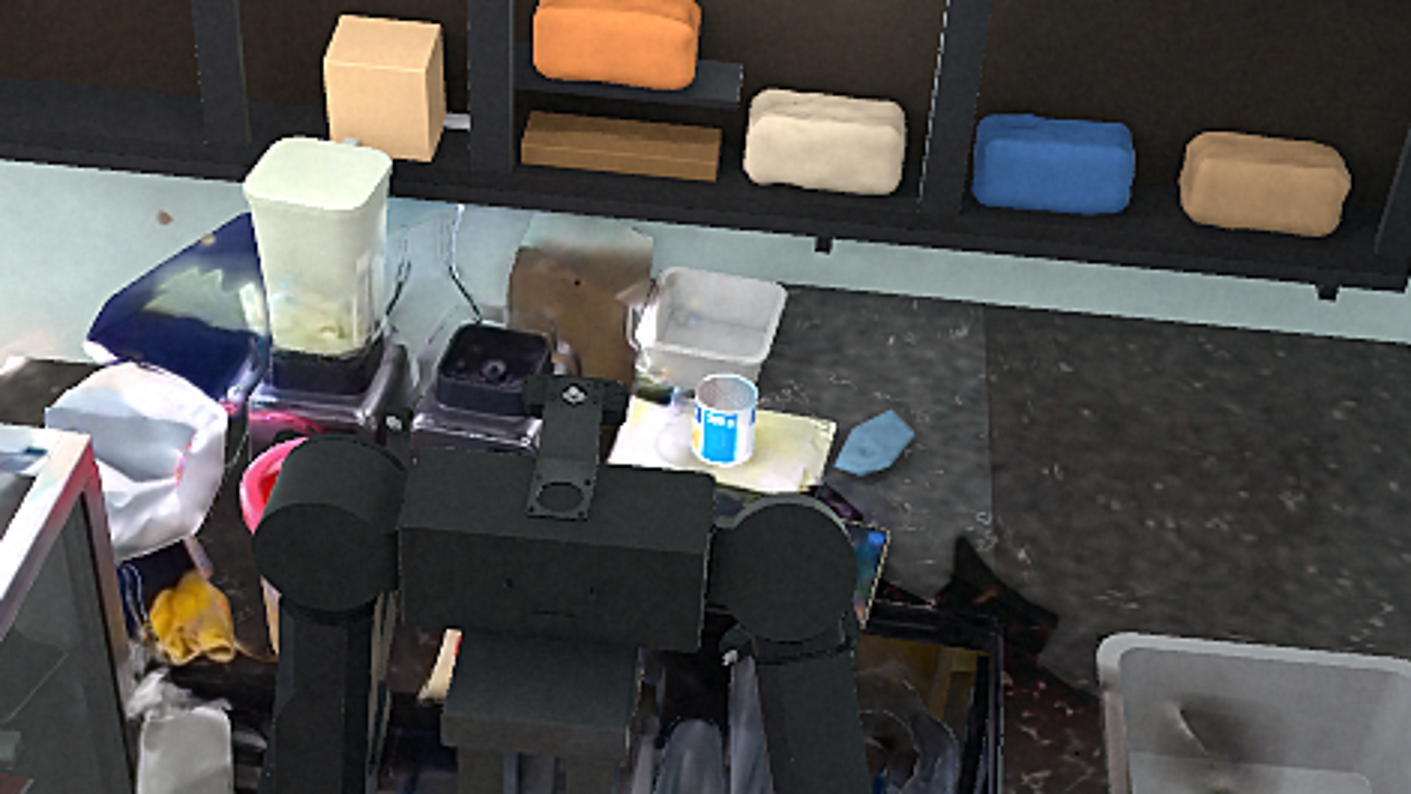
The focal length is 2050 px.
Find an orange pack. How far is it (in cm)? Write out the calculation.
Location: (639, 28)
Opposite edges: (533, 26), (697, 43)
Span in the image = √((697 − 533)² + (43 − 26)²) = 165 px
True span ≈ 19.3 cm
Distance from the camera = focal length × true span / span in the image = 2050 × 19.3 / 165 = 239.8 cm
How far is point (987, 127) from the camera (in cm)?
248.9
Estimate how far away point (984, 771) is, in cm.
253.1
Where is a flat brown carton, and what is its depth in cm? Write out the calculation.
Location: (636, 151)
Opposite edges: (524, 137), (718, 155)
Span in the image = √((718 − 524)² + (155 − 137)²) = 195 px
True span ≈ 23.9 cm
Distance from the camera = focal length × true span / span in the image = 2050 × 23.9 / 195 = 251.3 cm
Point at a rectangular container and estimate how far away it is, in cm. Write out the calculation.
Location: (708, 328)
Opposite edges: (641, 320), (772, 342)
Span in the image = √((772 − 641)² + (342 − 320)²) = 133 px
True span ≈ 16.4 cm
Distance from the camera = focal length × true span / span in the image = 2050 × 16.4 / 133 = 252.8 cm
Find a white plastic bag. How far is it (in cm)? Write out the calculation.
Location: (187, 765)
Opposite edges: (135, 779), (233, 774)
Span in the image = √((233 − 135)² + (779 − 774)²) = 98 px
True span ≈ 12.2 cm
Distance from the camera = focal length × true span / span in the image = 2050 × 12.2 / 98 = 255.2 cm
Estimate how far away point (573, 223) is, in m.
2.659
